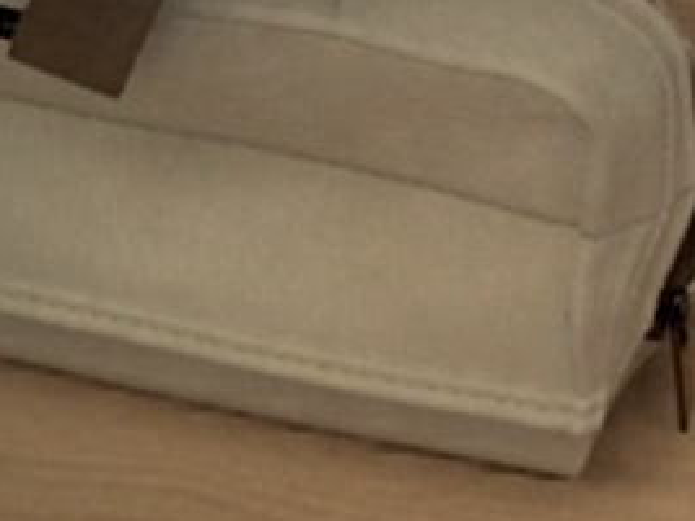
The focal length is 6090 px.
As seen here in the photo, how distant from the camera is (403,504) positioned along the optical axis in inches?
41.78

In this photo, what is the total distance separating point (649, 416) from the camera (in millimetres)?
1071

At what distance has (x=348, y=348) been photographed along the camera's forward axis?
3.379 feet

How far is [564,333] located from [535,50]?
0.07 m

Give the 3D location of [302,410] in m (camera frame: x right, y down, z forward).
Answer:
(-0.008, 0.026, 1.058)

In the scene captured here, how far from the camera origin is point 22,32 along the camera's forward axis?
3.154 ft

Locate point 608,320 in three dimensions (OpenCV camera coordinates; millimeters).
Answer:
(43, 10, 1011)

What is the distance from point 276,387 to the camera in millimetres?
1053

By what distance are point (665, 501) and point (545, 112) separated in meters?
0.12

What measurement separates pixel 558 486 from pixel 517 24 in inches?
5.04

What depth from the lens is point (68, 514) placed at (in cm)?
105.8

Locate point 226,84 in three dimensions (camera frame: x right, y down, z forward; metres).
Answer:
(-0.019, -0.028, 0.983)

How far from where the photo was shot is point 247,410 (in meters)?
1.06

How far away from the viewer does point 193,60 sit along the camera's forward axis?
3.204 feet

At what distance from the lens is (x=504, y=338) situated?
101.8 cm
